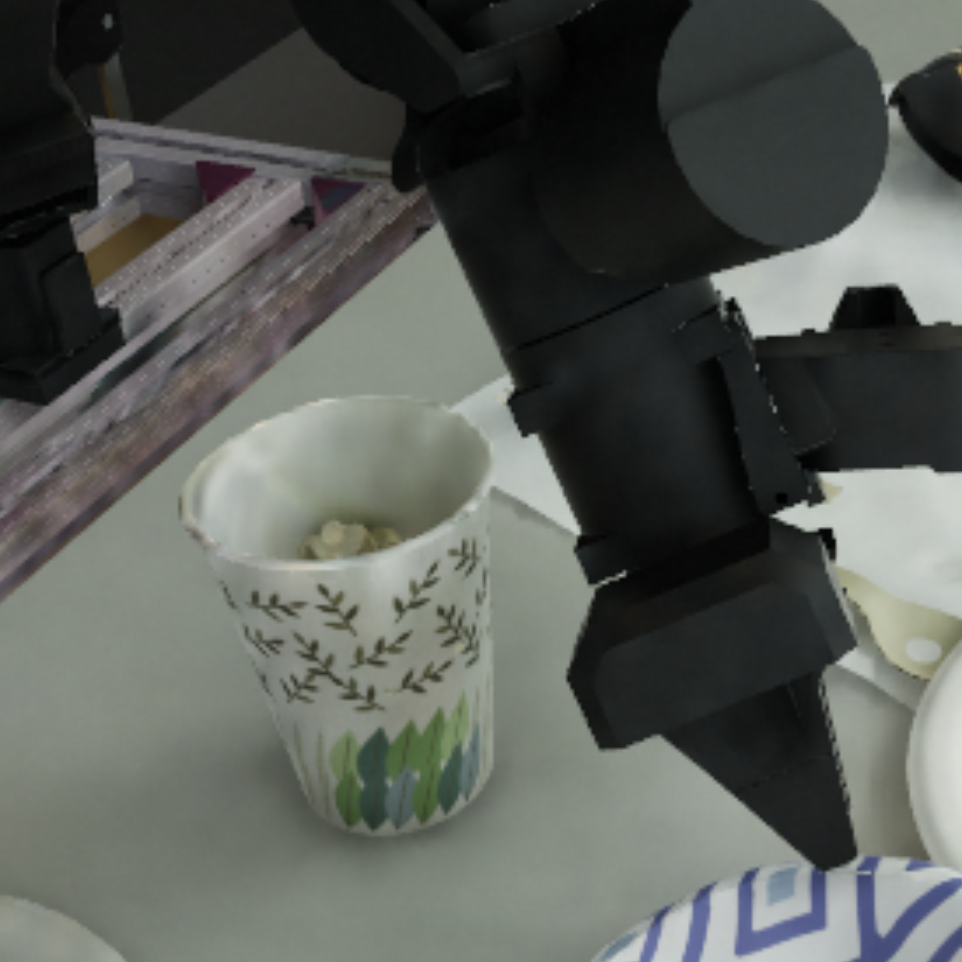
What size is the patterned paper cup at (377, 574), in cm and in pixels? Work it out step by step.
Real size ≈ 13.2 cm
Edges: (301, 406), (477, 793)
Size in pixels = √((477 − 301)² + (793 − 406)²) = 425 px
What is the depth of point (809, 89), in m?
0.422
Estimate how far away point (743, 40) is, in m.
0.417
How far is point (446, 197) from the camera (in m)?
0.487
